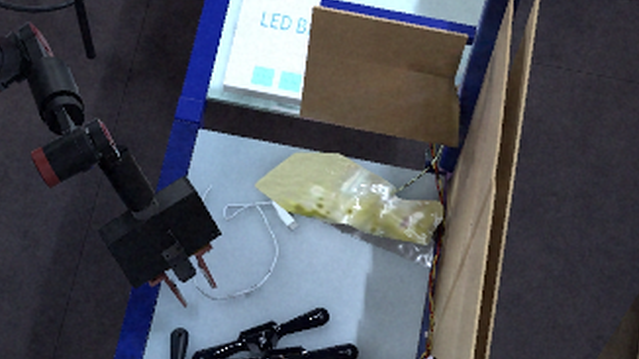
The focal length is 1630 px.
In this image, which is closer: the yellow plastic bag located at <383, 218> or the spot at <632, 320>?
the yellow plastic bag located at <383, 218>
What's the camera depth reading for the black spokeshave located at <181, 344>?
7.6ft
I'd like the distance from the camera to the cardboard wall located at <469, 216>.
6.9ft
